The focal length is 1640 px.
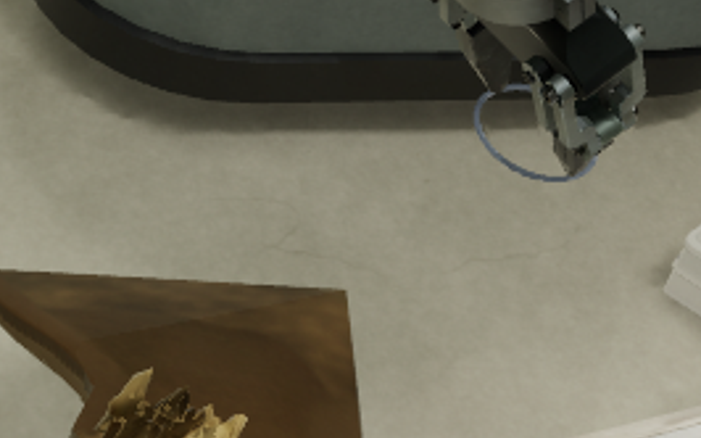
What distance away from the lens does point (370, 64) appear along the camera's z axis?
1.091m

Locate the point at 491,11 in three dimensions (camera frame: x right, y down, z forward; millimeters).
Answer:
(48, -71, 560)

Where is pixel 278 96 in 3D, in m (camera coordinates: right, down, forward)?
(-0.049, -0.082, 1.098)

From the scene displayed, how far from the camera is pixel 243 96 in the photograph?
109.2 cm

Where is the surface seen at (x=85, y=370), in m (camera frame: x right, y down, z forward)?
(-0.084, 0.048, 0.519)

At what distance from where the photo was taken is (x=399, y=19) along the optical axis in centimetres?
106.7

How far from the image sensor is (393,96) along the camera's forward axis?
112.1 cm

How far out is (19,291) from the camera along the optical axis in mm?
581

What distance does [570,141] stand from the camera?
605 mm

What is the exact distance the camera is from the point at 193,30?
41.36 inches

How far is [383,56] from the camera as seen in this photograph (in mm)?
1092

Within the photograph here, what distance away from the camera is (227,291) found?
61.4 cm
